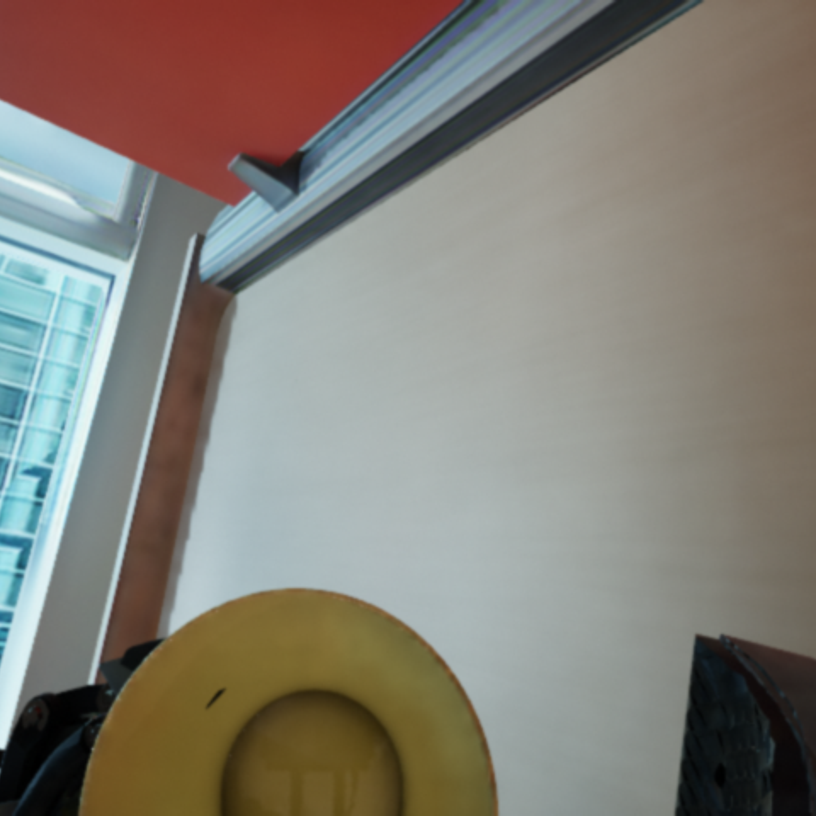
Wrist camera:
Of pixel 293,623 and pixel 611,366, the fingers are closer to pixel 293,623.
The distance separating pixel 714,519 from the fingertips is two hundred ninety-nine millimetres.
